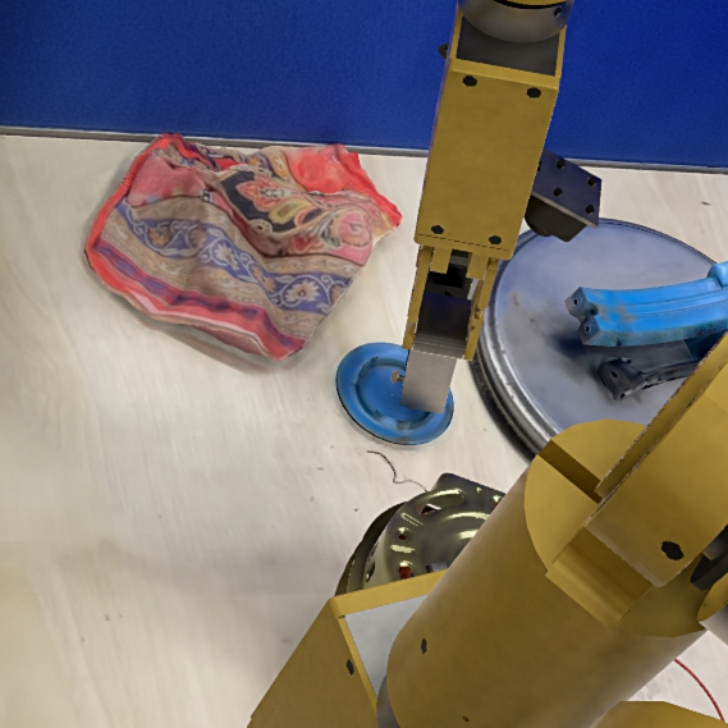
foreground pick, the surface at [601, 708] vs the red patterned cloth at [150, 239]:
the surface at [601, 708]
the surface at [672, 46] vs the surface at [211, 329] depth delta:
126 mm
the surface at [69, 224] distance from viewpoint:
804 mm
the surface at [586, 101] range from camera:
921 mm
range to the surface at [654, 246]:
910 mm
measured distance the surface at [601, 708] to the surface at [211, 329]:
445 mm
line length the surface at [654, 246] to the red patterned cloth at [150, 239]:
285 mm
